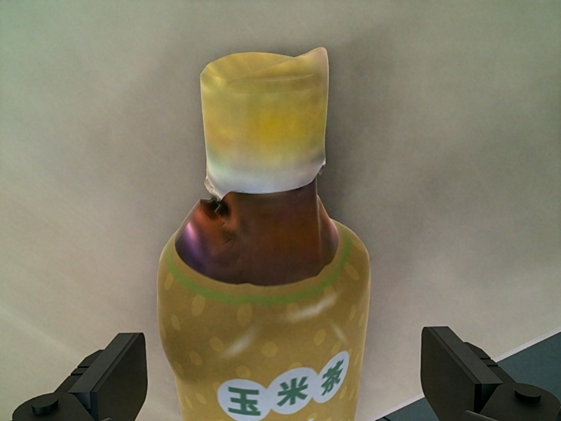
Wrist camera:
In this image, the depth of the surface at (x=27, y=164) is roughly 16 centimeters.
In this image, the depth of the surface at (x=504, y=203) is roughly 17 centimeters.
In this image, the depth of the surface at (x=195, y=246) is roughly 12 centimeters.
In this image, the depth of the surface at (x=299, y=64) is roughly 11 centimeters.
In this image, the depth of the surface at (x=348, y=78) is roughly 14 centimeters.
In this image, the depth of the surface at (x=462, y=413) is roughly 11 centimeters.
